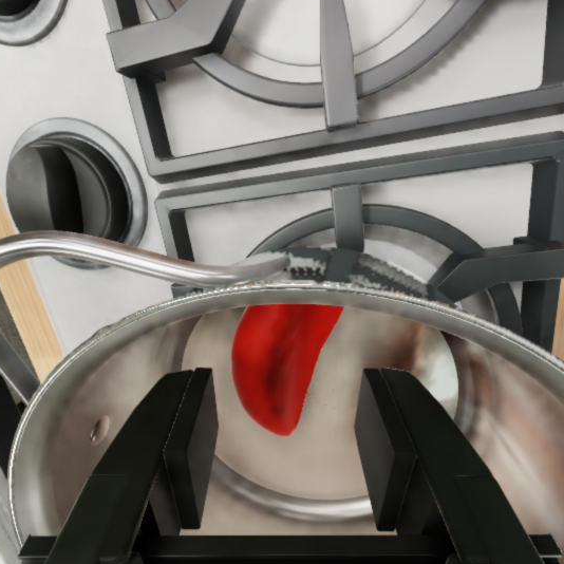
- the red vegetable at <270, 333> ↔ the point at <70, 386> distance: 0.05 metres.
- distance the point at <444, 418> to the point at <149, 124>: 0.12 metres.
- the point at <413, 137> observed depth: 0.11 metres.
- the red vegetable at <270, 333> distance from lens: 0.10 metres.
